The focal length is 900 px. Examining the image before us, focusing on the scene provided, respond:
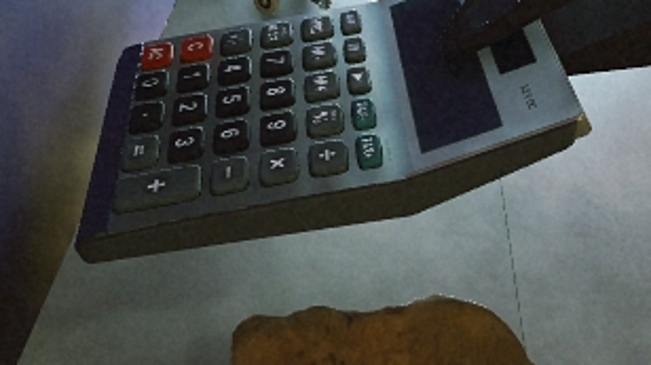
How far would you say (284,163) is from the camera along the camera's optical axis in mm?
254

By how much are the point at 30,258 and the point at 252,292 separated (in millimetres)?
162

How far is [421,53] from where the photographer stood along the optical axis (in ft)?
0.925

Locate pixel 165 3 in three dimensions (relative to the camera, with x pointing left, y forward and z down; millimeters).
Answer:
(161, 930, -183)

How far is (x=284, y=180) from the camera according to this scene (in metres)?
0.250

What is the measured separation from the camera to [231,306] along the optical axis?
427 millimetres

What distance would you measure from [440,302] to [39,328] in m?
0.172

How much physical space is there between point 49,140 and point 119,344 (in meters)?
0.170

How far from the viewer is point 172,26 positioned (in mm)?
607

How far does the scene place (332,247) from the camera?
0.468 m

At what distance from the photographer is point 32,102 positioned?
47.3 centimetres

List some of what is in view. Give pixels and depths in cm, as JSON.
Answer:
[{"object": "grey calculator", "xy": [254, 119], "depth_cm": 27.6}]

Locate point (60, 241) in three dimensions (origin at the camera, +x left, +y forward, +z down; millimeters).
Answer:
(171, 605, 38)

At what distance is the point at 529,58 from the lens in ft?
0.849

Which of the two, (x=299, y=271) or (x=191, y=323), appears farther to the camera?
(x=299, y=271)

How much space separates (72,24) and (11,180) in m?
0.116
